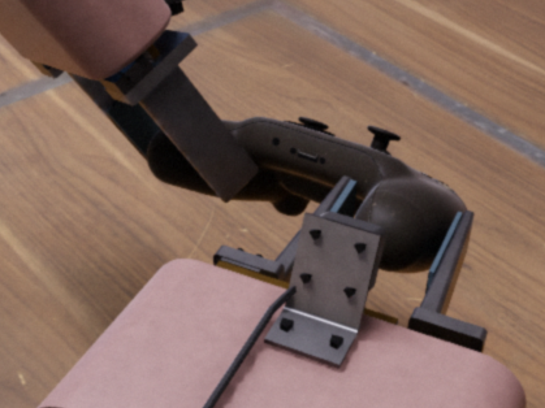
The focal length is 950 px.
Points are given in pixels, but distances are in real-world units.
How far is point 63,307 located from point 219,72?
288 mm

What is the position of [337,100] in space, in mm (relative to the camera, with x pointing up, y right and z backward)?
(84, 53, -771)

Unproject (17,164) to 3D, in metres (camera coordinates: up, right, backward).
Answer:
(0.029, -0.188, -0.702)

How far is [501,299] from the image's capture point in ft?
1.962

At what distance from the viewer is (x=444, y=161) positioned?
70.8 cm

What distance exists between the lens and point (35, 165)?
0.701 meters

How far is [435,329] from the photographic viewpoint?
336 mm

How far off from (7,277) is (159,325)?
314 millimetres

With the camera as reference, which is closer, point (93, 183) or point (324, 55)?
point (93, 183)

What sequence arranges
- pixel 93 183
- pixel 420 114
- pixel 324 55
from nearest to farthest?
pixel 93 183 → pixel 420 114 → pixel 324 55

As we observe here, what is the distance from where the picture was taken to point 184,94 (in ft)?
1.367

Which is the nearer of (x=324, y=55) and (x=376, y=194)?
(x=376, y=194)

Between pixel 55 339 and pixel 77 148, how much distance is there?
0.193 m

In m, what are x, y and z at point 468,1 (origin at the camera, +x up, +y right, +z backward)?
(0.192, 0.187, -0.903)

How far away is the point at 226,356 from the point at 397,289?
1.001 feet

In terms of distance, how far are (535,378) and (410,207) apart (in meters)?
0.215

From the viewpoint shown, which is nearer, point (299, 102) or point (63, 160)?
point (63, 160)

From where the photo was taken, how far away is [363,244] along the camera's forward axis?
313mm

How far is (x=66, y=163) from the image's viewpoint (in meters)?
0.703

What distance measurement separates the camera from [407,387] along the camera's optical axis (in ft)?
1.004

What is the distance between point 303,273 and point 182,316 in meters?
0.045

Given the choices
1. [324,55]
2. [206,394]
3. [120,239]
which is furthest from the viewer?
[324,55]

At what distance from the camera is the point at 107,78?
0.390m
